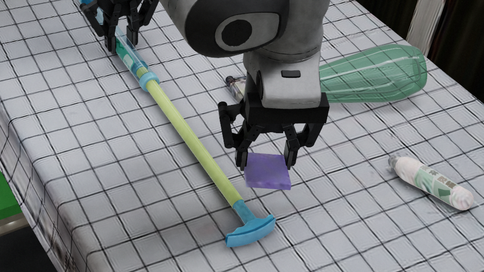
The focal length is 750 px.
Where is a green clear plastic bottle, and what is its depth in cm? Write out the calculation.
Location: (363, 74)
Edges: (369, 48), (377, 102)
Apparent size = √((377 − 369)² + (102 − 48)²) = 55 px
Physical size ≈ 8.9 cm
Depth = focal length × physical size / apparent size = 750 × 8.9 / 55 = 121.4 cm
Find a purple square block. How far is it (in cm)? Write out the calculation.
Location: (258, 176)
Edges: (243, 169), (288, 172)
Apparent size = √((288 − 243)² + (172 − 169)²) = 45 px
Physical size ≈ 5.8 cm
Depth = focal length × physical size / apparent size = 750 × 5.8 / 45 = 96.7 cm
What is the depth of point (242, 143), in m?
0.947
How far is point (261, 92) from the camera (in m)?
0.819
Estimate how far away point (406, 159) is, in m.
1.105
